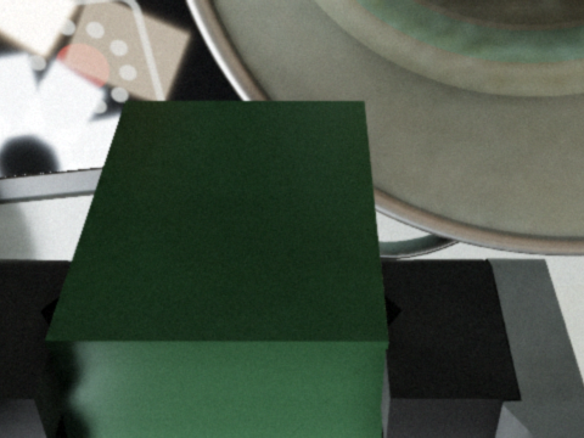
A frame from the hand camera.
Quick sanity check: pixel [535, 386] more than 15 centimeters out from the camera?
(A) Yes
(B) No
(B) No
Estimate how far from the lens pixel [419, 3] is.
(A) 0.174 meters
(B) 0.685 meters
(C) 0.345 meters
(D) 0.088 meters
(A) 0.174 meters
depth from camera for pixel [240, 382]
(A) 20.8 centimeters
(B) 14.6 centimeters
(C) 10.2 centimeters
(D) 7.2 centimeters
(D) 7.2 centimeters
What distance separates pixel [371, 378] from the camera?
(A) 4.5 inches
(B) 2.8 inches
(B) 2.8 inches
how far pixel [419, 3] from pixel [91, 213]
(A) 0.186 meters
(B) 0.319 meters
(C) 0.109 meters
(C) 0.109 meters
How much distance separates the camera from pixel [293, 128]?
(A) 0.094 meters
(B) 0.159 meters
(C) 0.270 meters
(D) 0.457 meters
(A) 0.094 meters
